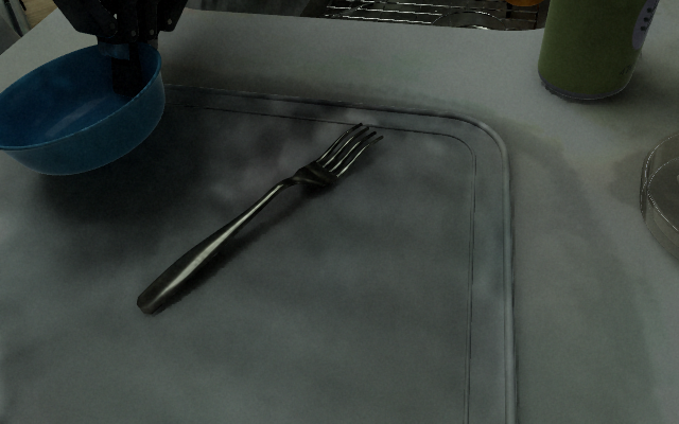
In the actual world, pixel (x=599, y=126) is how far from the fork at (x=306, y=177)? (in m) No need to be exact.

0.20m.

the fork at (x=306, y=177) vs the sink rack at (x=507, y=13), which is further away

The sink rack.

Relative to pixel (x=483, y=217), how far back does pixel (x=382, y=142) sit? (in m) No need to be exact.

0.05m.

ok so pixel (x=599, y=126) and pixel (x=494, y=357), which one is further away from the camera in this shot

Pixel (x=599, y=126).

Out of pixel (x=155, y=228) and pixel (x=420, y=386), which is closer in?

Pixel (x=420, y=386).

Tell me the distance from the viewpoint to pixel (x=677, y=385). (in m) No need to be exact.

0.24m.

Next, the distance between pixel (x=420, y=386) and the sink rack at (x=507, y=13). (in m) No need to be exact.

0.80m.

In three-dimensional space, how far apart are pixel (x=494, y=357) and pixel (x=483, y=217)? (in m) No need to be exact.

0.09m.

